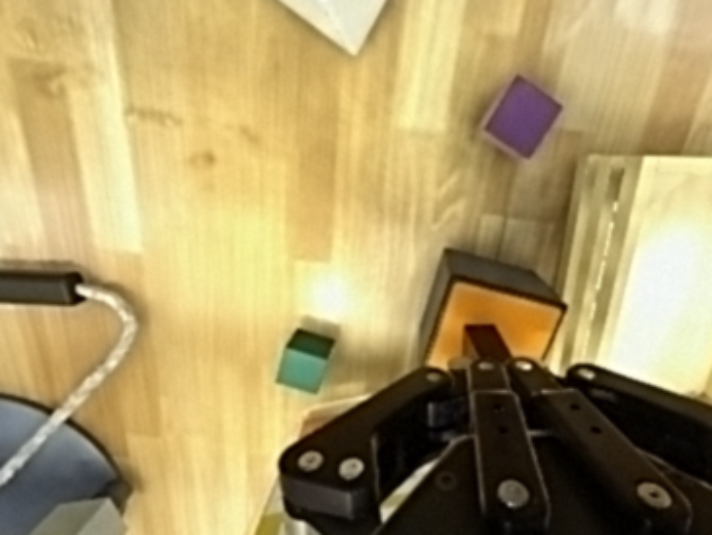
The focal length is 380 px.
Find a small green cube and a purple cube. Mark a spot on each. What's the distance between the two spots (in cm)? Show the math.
Small green cube: at (301, 350), depth ≈ 21.0 cm
Purple cube: at (521, 116), depth ≈ 16.5 cm
Offset across the image ≈ 15.3 cm
Depth offset = 21.0 − 16.5 = 4.5 cm
Total distance = √(offset across the image² + depth offset²) = √(15.3² + 4.5²) = 15.9 cm
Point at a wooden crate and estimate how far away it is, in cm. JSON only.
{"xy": [660, 272], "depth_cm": 21.3}
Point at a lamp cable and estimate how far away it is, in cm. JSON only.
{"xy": [10, 280], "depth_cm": 20.7}
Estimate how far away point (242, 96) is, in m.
0.187
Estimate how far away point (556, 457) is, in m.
0.089
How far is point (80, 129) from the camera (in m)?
0.193
